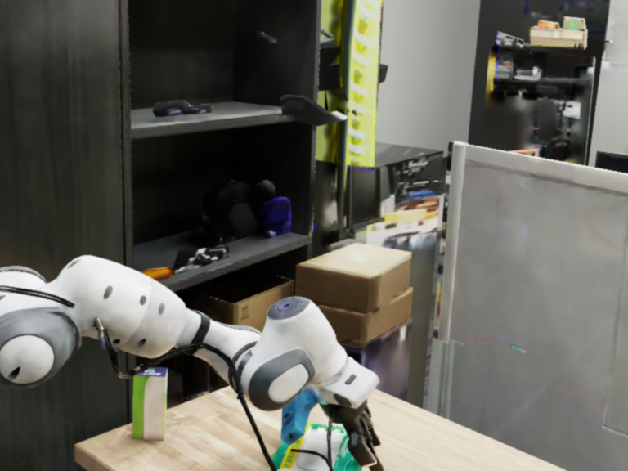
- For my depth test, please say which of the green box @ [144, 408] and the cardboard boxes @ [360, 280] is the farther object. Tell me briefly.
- The cardboard boxes, I'd say.
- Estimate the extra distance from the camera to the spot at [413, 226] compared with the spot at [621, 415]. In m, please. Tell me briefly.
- About 0.65 m.
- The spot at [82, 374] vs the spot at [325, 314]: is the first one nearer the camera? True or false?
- True
